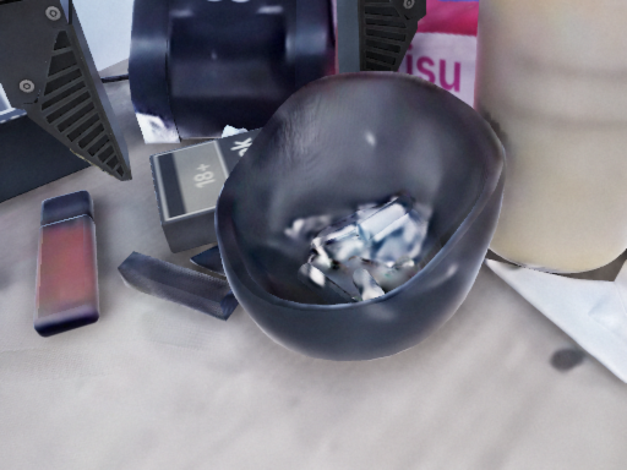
The reddish-brown lighter at 56,296 is how far from the camera?
=> about 215 mm
How far is the white scrap at 598,311 from where the picture was taken?
=> about 191 mm
I need to know if the black ashtray at 352,118 is closer than 100 mm to the camera. Return a boolean.
=> false
Does the surface at 581,264 fall at a range of less than 98 mm from the camera? Return a boolean.
=> false
